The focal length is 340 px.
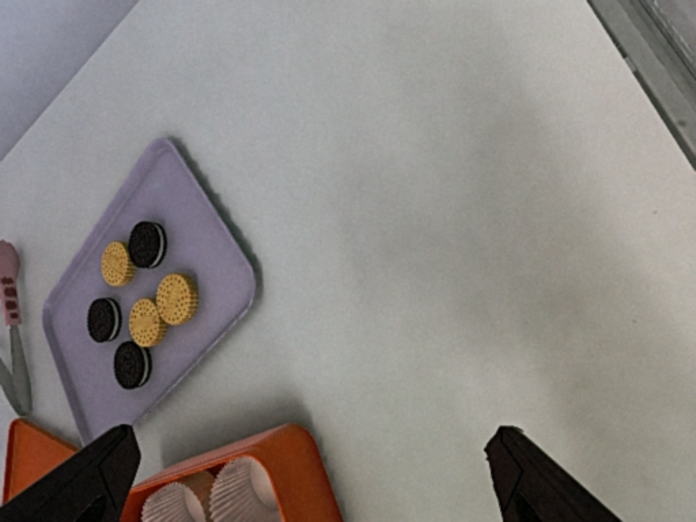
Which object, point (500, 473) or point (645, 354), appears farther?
point (645, 354)

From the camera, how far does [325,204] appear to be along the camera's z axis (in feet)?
0.895

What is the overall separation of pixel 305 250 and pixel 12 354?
1.549 feet

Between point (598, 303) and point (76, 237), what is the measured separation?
21.53 inches

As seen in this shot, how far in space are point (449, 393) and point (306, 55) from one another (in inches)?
11.34

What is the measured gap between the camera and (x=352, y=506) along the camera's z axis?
24.9cm

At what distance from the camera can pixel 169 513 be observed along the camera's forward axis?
310mm

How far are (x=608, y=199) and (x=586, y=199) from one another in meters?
0.010

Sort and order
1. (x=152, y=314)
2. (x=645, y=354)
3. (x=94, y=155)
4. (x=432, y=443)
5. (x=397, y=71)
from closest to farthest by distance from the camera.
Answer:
1. (x=645, y=354)
2. (x=432, y=443)
3. (x=397, y=71)
4. (x=152, y=314)
5. (x=94, y=155)

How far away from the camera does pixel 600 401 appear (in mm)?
188

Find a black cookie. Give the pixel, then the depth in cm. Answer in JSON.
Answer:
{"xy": [129, 363], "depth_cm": 34.9}

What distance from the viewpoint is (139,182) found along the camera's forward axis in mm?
378

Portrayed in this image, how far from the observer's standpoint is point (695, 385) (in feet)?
0.561

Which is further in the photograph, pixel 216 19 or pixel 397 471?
pixel 216 19

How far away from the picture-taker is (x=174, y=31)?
36.9 centimetres

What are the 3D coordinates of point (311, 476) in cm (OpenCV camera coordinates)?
(-2.6, 15.4, 24.4)

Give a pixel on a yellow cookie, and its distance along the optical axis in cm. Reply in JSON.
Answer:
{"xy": [178, 294], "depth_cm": 32.3}

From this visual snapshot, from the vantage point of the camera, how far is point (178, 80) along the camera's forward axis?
36.2 cm

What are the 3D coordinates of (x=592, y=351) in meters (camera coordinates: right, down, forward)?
(0.136, 0.050, 0.190)
